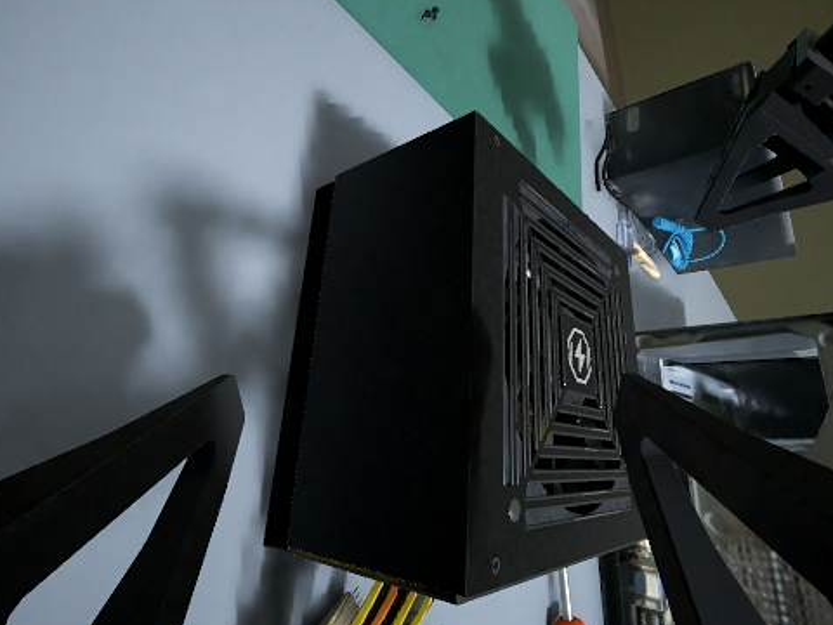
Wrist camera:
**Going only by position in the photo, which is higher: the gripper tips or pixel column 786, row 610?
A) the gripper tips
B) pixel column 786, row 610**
A)

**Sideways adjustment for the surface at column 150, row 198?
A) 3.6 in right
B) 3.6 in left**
B)

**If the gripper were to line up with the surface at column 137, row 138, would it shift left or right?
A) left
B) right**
A)

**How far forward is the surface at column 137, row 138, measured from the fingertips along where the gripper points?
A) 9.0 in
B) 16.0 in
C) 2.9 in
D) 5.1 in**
C)

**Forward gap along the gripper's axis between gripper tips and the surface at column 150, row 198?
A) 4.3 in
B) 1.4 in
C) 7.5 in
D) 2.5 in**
D)

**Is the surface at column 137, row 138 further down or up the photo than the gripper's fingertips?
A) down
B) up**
B)

